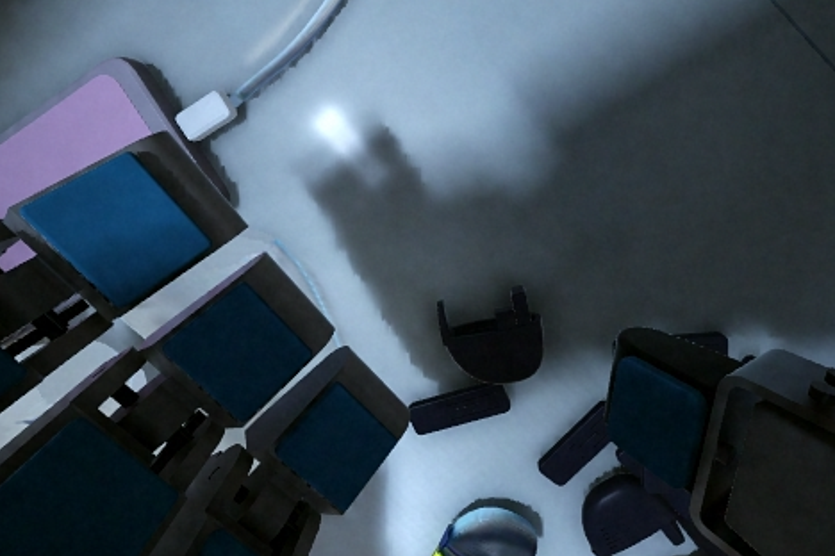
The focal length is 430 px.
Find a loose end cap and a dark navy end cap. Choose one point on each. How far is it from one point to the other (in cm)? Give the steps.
Loose end cap: at (518, 357), depth ≈ 15.8 cm
Dark navy end cap: at (603, 512), depth ≈ 17.0 cm
Gap in the image plane ≈ 7.5 cm
Depth gap = 17.0 - 15.8 = 1.2 cm
Distance = √(gap in the image plane² + depth gap²) = √(7.5² + 1.2²) = 7.6 cm
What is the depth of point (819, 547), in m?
0.067
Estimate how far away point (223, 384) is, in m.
0.083
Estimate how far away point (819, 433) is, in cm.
6.8
